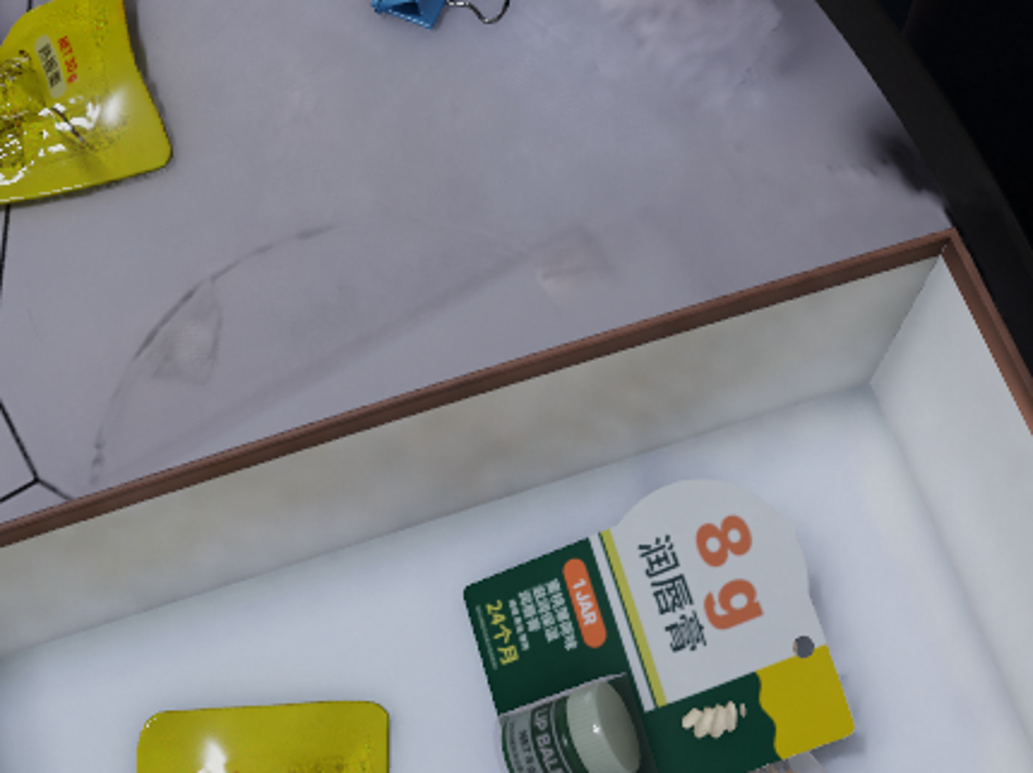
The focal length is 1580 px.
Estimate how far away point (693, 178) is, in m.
0.586
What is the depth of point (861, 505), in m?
0.535
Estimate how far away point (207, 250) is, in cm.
59.5
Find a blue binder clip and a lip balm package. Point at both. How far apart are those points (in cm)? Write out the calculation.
Blue binder clip: at (421, 18), depth ≈ 61.7 cm
Lip balm package: at (693, 579), depth ≈ 50.0 cm
Gap across the image ≈ 22.6 cm
Depth gap = 61.7 − 50.0 = 11.7 cm
Distance = √(gap across the image² + depth gap²) = √(22.6² + 11.7²) = 25.4 cm
